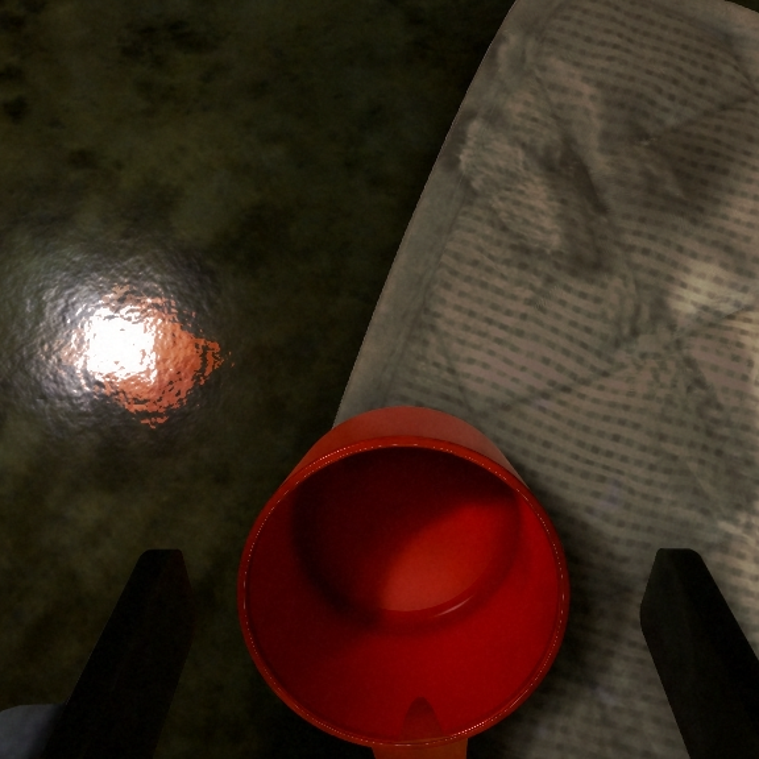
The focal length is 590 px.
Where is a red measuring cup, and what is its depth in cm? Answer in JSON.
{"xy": [423, 650], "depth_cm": 12.1}
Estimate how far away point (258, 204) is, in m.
0.16
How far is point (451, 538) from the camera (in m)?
0.13
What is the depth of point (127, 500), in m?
0.14
